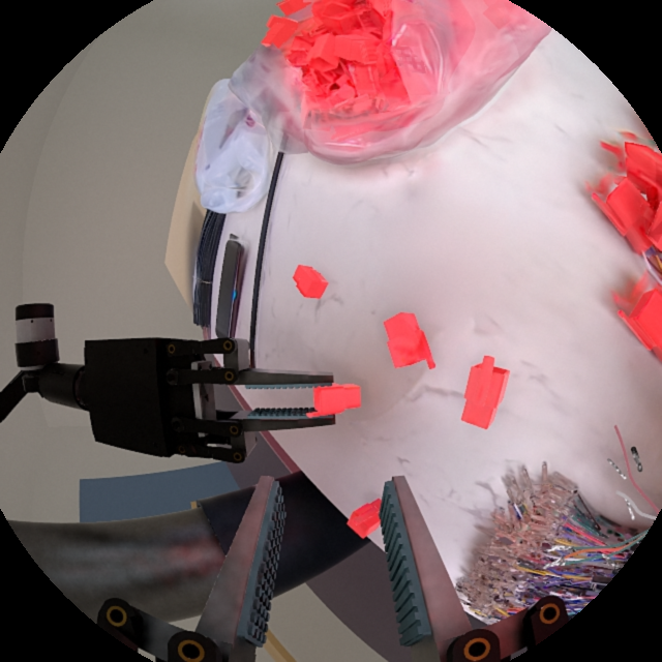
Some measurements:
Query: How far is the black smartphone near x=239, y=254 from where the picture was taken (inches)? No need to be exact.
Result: 13
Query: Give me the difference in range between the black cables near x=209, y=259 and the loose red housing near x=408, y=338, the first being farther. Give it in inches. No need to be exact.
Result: 14
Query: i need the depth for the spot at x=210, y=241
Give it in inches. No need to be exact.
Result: 18
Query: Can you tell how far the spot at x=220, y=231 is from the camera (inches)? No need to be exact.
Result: 18
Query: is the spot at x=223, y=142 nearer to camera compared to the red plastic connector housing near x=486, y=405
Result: No.
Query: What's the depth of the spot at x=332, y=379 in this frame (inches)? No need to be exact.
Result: 7
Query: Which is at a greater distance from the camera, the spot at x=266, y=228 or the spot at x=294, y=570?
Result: spot at x=266, y=228
